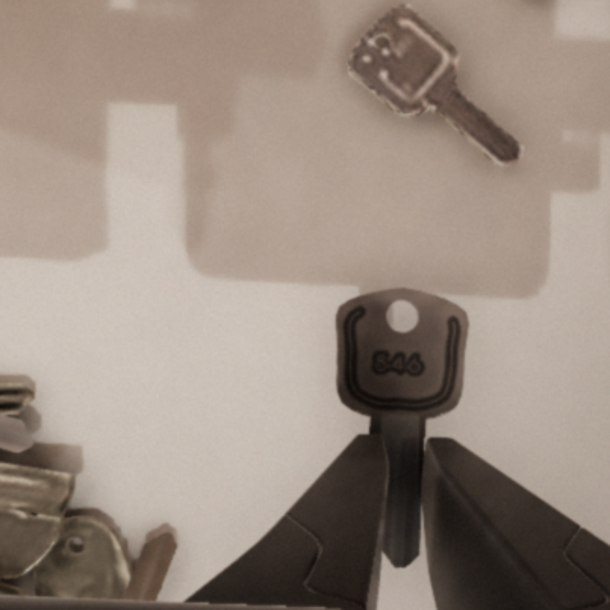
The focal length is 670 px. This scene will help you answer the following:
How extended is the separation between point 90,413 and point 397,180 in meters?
0.090

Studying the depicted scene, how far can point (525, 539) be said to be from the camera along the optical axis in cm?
6.7

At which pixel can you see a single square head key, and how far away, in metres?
[417, 61], 0.159 metres

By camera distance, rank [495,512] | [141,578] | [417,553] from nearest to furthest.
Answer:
[495,512] < [417,553] < [141,578]

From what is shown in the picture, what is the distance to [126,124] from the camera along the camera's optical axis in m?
0.165

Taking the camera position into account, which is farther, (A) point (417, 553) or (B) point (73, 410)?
(B) point (73, 410)

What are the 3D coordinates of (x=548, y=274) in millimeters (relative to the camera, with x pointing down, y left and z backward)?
(-7, -57, -153)

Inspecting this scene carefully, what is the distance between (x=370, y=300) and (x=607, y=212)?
7.7cm

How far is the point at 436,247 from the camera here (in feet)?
0.512

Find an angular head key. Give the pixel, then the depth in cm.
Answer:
[398, 377], 10.9 cm

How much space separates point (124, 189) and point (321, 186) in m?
0.046

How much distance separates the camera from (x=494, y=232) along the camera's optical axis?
0.155m

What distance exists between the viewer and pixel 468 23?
16.1 centimetres

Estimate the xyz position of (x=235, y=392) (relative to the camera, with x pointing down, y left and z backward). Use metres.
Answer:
(0.021, 0.016, -0.155)

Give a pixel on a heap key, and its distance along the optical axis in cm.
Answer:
[24,535], 15.0 cm

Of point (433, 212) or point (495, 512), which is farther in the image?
point (433, 212)

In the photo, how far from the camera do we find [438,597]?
89 mm

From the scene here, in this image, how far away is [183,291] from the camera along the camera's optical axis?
15.9 cm

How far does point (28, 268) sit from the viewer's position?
6.39 inches

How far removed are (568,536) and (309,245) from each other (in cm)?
10.1
